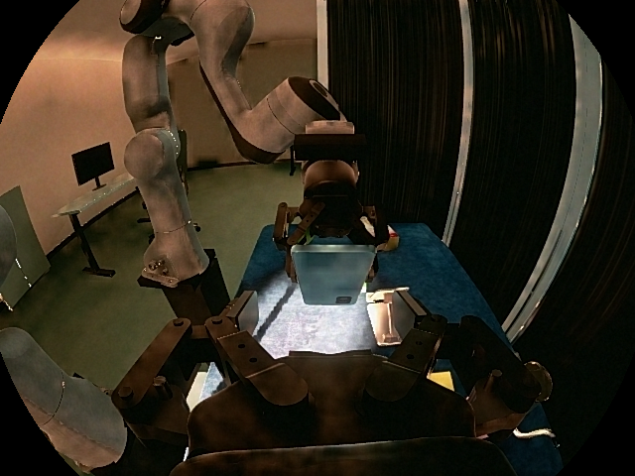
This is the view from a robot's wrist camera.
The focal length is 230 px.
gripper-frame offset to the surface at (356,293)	right by 45 mm / down by 51 mm / forward by 132 mm
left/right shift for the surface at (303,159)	left by 23 mm
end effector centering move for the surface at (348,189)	right by 36 mm / up by 77 mm
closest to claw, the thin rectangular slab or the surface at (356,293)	the thin rectangular slab
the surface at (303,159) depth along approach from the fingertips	159 mm
